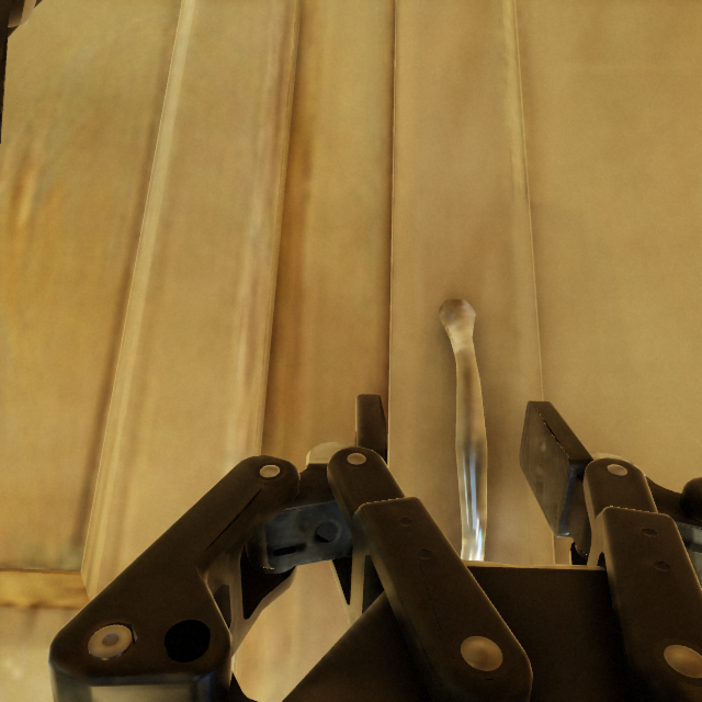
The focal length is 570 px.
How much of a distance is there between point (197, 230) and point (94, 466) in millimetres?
100

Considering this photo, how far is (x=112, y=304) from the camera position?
0.23 m

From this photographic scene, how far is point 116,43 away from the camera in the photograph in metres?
0.28

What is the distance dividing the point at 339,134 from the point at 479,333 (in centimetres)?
12.4

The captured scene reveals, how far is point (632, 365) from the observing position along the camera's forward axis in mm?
218

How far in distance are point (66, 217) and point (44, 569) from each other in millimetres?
143

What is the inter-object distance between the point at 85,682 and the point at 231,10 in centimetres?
28.3

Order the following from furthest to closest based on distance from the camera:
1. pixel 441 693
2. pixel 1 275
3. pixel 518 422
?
pixel 1 275, pixel 518 422, pixel 441 693

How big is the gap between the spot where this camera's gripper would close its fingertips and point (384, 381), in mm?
63

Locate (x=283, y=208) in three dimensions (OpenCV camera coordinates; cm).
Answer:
(-3.1, -6.5, 25.7)

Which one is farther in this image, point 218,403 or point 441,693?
point 218,403

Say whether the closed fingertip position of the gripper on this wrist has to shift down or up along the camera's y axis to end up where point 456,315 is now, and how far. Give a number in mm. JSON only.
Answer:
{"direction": "up", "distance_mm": 36}

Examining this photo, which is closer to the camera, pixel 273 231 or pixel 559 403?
pixel 559 403

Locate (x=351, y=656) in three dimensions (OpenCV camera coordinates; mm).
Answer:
(0, 42, 77)

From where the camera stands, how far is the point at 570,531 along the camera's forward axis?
134mm

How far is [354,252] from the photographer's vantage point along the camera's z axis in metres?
0.25

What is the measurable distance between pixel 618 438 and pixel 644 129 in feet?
0.46

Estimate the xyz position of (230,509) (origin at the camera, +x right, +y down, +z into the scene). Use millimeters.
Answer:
(-22, 29, 104)

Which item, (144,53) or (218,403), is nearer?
(218,403)

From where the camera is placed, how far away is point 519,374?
0.683 feet

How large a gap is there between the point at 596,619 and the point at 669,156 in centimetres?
23.0

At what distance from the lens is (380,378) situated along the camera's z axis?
23.2 cm

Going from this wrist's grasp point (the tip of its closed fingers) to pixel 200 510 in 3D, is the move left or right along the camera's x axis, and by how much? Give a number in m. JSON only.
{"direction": "left", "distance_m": 0.057}

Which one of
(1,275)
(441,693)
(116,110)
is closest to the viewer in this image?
(441,693)

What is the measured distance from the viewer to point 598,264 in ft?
0.76

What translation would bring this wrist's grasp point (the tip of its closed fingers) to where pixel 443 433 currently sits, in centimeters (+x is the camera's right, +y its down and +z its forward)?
(0.3, 0.7, 3.1)

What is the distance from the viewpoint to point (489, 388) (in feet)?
0.68
